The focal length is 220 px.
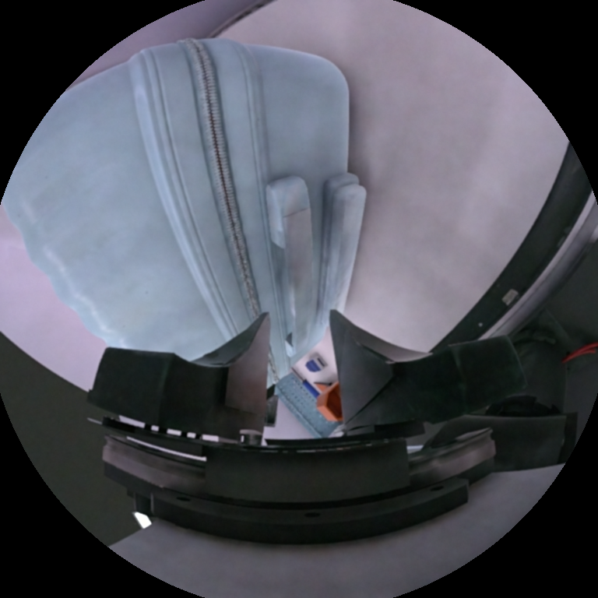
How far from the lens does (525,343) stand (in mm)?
90

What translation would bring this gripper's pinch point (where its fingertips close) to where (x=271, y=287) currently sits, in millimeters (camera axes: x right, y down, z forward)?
(-23, -16, 25)

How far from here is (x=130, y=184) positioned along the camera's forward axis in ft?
0.214

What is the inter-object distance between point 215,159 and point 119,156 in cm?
4.6

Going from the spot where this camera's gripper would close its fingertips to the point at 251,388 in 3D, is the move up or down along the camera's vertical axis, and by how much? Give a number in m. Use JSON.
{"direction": "down", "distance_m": 0.030}

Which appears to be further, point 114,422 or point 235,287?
point 235,287

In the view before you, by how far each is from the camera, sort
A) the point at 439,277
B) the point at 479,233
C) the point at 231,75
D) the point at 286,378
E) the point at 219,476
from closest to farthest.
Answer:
1. the point at 219,476
2. the point at 231,75
3. the point at 479,233
4. the point at 439,277
5. the point at 286,378

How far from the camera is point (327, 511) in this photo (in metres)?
0.021

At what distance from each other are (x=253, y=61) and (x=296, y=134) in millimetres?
54

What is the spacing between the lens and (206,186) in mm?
88

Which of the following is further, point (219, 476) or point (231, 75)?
point (231, 75)

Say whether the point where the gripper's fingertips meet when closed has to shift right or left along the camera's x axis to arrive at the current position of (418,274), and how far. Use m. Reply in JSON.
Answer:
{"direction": "right", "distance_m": 0.106}

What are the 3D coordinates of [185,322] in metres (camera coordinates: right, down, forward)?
(-0.078, 0.016, 0.134)

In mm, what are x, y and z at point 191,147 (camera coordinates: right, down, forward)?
(-48, -67, 70)

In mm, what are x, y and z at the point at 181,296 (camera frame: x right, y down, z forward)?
(-73, -2, 119)

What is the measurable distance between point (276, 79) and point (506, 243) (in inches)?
6.85

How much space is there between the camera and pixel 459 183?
10.3 cm

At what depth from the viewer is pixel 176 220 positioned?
0.293 ft

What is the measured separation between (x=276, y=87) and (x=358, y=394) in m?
0.157

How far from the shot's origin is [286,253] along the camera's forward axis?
5.39 inches

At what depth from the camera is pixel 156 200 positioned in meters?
0.078

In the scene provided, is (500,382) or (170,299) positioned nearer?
(500,382)

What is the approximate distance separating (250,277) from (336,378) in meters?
0.391

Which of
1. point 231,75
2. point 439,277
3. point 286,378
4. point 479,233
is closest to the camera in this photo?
point 231,75

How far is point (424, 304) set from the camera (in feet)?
0.604

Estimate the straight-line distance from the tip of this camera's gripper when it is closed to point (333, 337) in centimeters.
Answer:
2.7

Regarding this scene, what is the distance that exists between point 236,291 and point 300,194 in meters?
0.076
